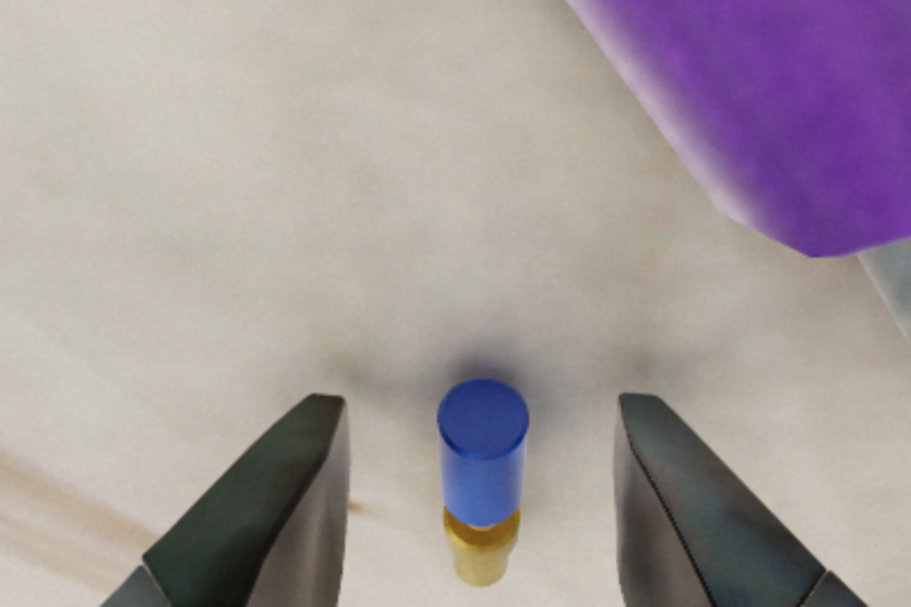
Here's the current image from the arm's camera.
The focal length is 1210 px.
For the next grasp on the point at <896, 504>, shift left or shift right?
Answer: Right
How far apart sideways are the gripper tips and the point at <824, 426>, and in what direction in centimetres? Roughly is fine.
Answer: Right: 4 centimeters
